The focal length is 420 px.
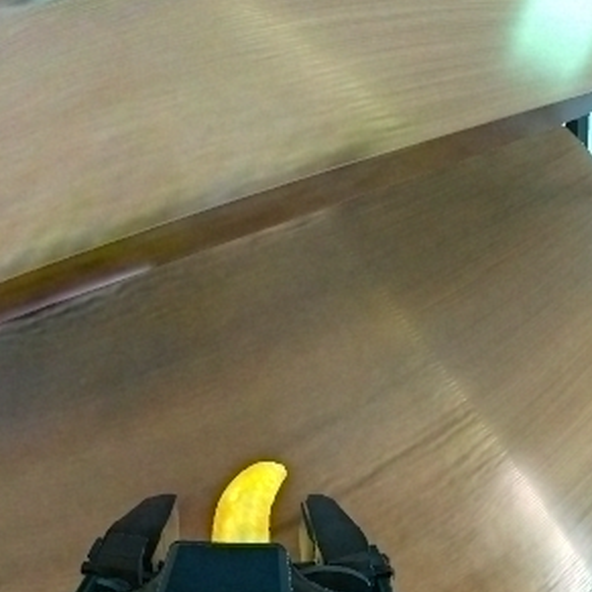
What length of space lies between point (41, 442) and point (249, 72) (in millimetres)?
195

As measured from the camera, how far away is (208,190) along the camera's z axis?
0.08m

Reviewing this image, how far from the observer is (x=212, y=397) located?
20.1 centimetres

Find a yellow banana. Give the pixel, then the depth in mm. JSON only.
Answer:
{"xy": [247, 505], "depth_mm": 161}

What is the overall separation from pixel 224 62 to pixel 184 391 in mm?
153

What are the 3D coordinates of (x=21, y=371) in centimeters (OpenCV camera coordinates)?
(-14.5, 4.7, 19.2)

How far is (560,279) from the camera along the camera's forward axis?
24.7 centimetres

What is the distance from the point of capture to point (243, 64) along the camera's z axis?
102 millimetres

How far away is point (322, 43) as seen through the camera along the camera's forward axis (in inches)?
4.33

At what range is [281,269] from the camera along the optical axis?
23.4 centimetres

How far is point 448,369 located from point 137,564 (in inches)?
6.86

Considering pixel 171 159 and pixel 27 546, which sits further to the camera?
pixel 27 546

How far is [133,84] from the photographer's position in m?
0.10

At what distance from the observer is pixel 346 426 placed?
0.658ft

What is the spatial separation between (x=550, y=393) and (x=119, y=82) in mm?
257

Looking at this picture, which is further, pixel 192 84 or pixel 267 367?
pixel 267 367

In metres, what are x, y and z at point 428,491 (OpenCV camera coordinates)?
(0.066, 0.098, 0.189)

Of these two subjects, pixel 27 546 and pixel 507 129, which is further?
pixel 27 546
